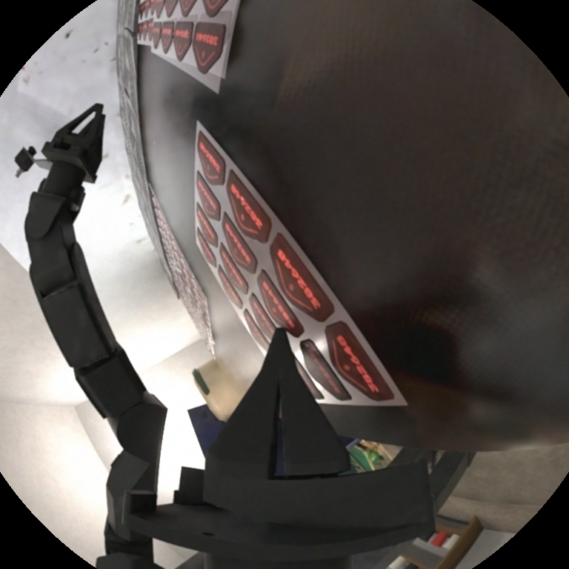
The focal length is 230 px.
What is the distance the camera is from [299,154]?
6.2 centimetres

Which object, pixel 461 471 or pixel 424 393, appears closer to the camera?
pixel 424 393

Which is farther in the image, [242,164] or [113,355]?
[113,355]

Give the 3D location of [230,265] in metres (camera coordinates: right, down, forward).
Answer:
(-0.035, -0.012, 0.149)

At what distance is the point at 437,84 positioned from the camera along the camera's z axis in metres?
0.025

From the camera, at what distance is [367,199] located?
5.2 cm

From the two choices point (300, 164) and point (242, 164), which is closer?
point (300, 164)

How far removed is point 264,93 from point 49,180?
306 mm

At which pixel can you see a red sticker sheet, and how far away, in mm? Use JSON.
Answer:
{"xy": [235, 224], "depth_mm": 115}

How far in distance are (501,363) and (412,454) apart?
49.3cm

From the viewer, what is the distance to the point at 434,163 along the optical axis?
3.4 centimetres

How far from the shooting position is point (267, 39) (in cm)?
4.4

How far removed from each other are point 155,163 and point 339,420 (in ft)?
1.134

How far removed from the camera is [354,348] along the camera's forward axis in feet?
0.257

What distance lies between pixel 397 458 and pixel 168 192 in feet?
1.987

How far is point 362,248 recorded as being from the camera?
2.38 inches

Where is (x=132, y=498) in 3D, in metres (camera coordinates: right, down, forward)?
(-0.048, 0.067, 0.040)

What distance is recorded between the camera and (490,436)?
0.134ft
